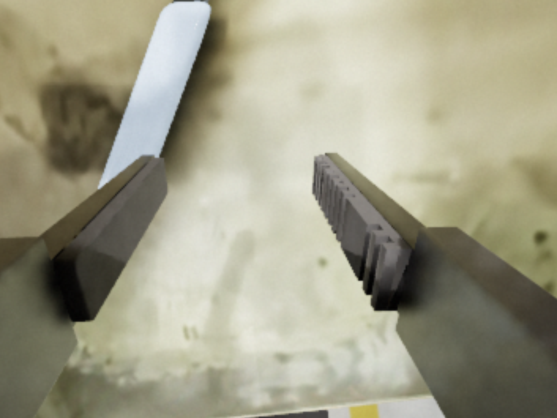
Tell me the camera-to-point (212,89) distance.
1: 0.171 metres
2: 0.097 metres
1

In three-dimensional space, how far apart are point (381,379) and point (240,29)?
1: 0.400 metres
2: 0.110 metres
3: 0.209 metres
3

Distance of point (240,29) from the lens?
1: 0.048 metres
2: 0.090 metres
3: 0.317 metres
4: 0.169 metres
4

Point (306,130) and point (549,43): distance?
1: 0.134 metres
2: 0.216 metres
1

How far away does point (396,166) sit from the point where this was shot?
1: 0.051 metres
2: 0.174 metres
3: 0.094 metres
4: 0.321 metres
2

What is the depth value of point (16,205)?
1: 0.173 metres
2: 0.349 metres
1

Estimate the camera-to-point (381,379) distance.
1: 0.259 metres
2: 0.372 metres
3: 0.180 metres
3

